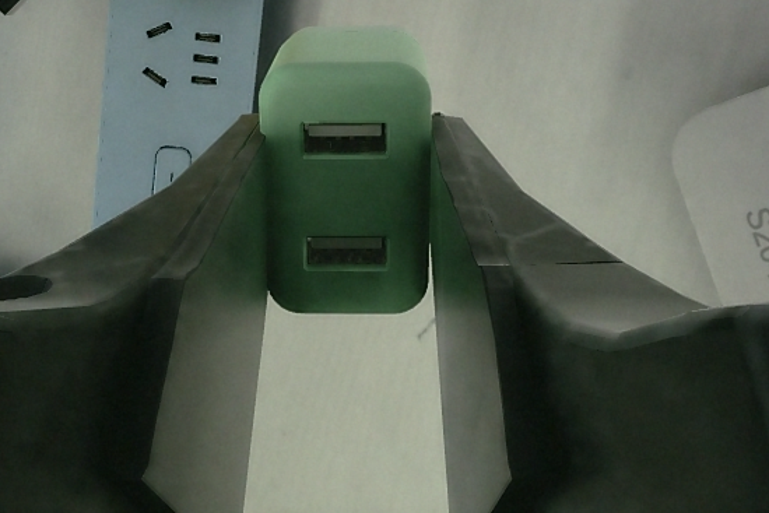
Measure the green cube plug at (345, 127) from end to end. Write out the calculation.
Physical span ≈ 5.0 cm
Edges: (345, 26), (345, 314)
Apparent span = 314 − 26 = 288 px
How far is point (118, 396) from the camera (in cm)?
7.3
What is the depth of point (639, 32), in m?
0.22
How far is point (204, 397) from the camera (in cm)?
9.3
